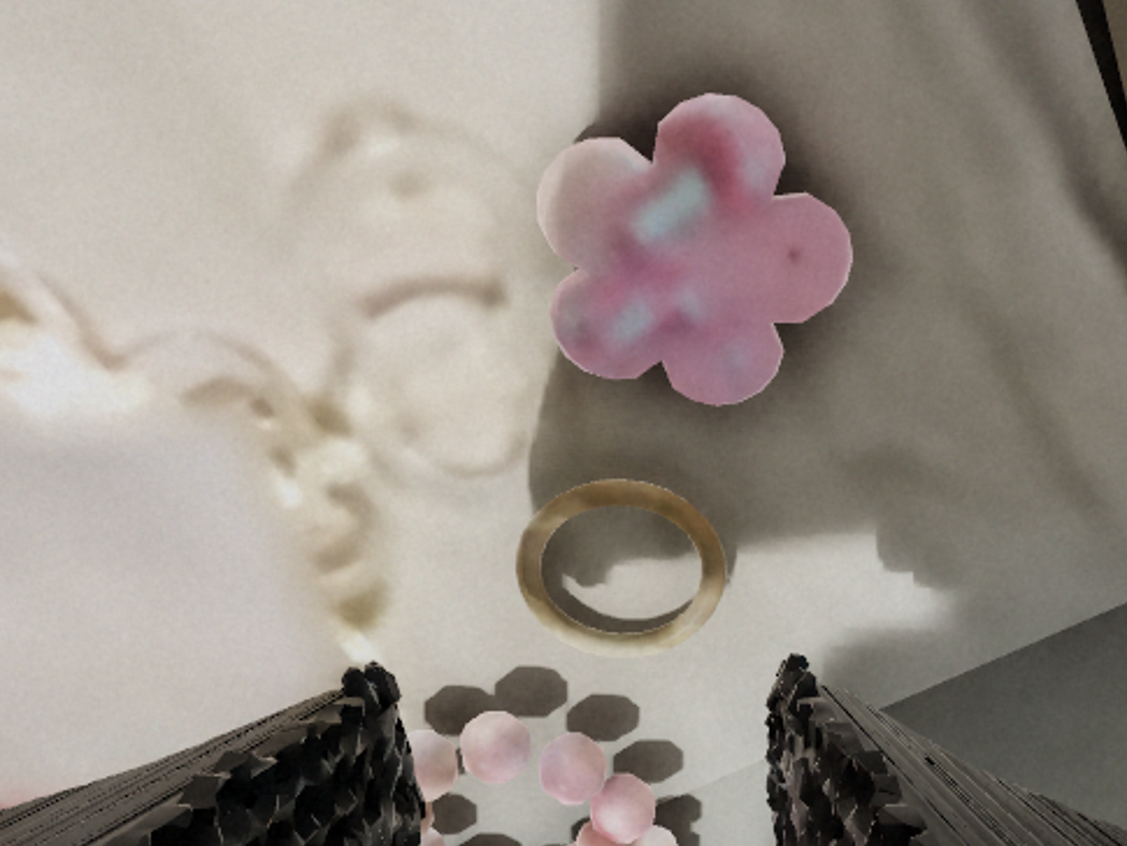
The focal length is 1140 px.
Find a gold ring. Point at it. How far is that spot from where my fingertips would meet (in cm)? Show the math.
Where the fingertips would meet: at (597, 737), depth ≈ 10.6 cm
Gold ring: at (565, 500), depth ≈ 11.8 cm
Forward = object depth - fingertip depth = 11.8 - 10.6 = 1.2 cm
Right of the fingertips ≈ -0.4 cm
Down from the fingertips ≈ -2.3 cm
Total distance = √(forward² + right² + down²) = √(1.2² + (-0.4)² + (-2.3)²) = 2.6 cm
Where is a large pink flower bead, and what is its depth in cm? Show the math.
Location: (656, 231)
Edges: (548, 315), (828, 206)
Size in pixels = √((828 - 548)² + (315 - 206)²) = 300 px
Physical size ≈ 2.7 cm
Distance from the camera = focal length · physical size / size in pixels = 1140 · 2.7 / 300 = 10.3 cm
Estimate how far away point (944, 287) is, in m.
0.108
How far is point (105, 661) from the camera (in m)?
0.135
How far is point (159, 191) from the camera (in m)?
0.104
